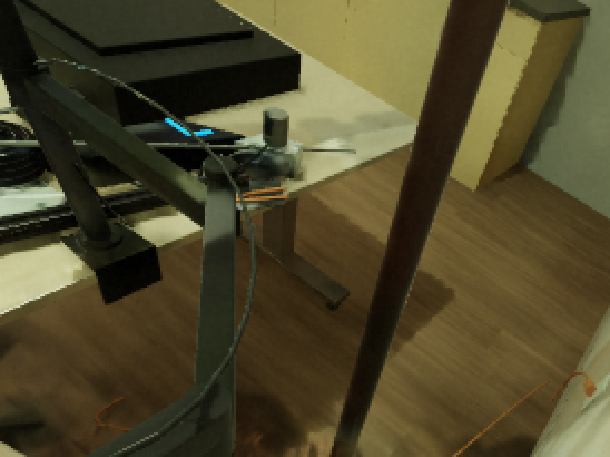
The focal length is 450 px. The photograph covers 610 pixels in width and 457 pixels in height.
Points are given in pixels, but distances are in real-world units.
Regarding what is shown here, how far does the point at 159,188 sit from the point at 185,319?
114.7 cm

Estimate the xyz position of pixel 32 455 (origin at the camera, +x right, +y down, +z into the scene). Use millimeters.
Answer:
(-590, 559, 1284)

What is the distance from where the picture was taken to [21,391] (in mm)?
1417

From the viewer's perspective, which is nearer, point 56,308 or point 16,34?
point 16,34

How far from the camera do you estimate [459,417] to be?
133.2 cm

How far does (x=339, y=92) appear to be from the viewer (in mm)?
1313

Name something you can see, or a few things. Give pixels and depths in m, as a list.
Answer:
- dark grey cylinder (279, 130): 0.929 m

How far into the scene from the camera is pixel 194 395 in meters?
0.251

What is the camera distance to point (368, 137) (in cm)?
115.7

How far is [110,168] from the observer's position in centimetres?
89.0

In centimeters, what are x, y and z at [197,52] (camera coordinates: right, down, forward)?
(-17.6, -34.3, 112.9)

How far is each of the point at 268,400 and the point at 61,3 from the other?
1.003 m

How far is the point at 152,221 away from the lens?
0.854m

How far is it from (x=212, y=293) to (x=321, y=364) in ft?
3.956

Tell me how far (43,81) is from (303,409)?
3.436 feet

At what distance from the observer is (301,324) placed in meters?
1.612

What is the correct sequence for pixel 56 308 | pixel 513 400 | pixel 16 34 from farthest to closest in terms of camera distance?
pixel 56 308, pixel 513 400, pixel 16 34
